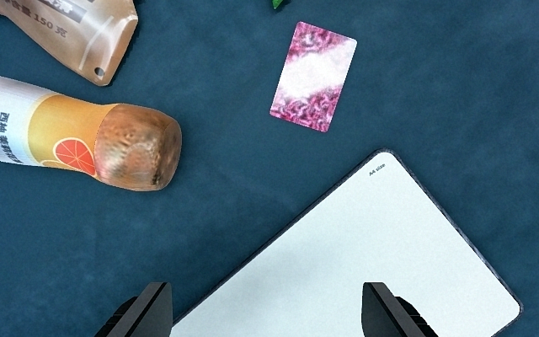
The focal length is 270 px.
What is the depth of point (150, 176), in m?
0.201
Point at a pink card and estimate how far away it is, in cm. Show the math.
Pixel: (322, 56)
Edges: (297, 123), (328, 30)
Size in the image = sqrt((328 - 297)^2 + (123 - 30)^2) = 98 px
True size: about 8.5 cm
Depth = focal length * true size / size in the image = 270 * 8.5 / 98 = 23.4 cm
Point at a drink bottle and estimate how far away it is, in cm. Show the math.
Pixel: (64, 140)
Edges: (78, 170), (92, 103)
Size in the image = sqrt((92 - 78)^2 + (170 - 103)^2) = 68 px
True size: about 5.3 cm
Depth = focal length * true size / size in the image = 270 * 5.3 / 68 = 21.0 cm
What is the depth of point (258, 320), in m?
0.271
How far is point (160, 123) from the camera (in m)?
0.204
